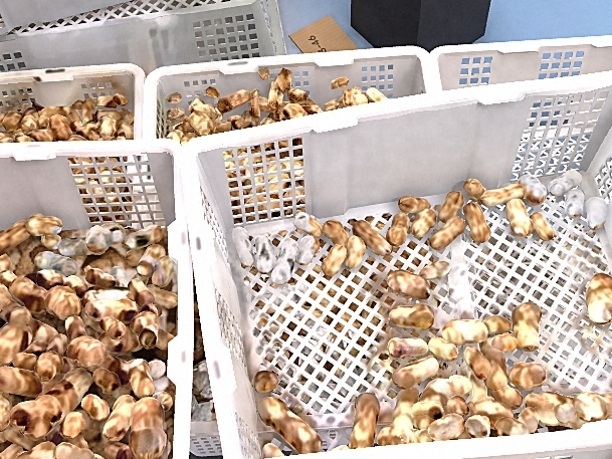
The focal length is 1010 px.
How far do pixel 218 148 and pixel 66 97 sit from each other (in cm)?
40.3

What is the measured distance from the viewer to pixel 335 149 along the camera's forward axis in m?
1.02

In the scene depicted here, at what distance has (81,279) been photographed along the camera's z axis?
3.554 feet

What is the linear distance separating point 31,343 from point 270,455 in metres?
0.27

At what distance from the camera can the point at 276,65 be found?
4.108 feet

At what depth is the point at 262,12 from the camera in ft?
4.41

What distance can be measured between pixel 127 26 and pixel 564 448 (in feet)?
2.80

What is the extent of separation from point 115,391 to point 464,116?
44.4cm

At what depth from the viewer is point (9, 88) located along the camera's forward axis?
1286 mm

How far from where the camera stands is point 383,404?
102.9 cm

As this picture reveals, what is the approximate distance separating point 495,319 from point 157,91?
0.50 m

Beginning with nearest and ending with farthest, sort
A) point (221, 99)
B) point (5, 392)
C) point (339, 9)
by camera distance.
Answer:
point (5, 392)
point (221, 99)
point (339, 9)

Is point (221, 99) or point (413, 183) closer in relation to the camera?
point (413, 183)

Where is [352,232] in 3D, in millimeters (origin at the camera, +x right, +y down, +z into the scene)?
(51, 3, 1117)

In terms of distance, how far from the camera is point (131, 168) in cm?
119.5

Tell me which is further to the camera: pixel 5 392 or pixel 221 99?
pixel 221 99

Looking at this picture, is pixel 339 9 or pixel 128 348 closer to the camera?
pixel 128 348

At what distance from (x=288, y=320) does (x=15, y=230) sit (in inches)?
12.24

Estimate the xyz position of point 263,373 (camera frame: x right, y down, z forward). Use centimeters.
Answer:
(-4.4, 14.7, 104.2)

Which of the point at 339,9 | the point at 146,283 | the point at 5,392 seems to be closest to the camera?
the point at 5,392

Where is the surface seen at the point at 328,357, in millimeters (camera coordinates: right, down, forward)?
(23, 133, 1059)

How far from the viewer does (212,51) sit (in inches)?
58.59

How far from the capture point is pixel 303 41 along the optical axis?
148.8 cm
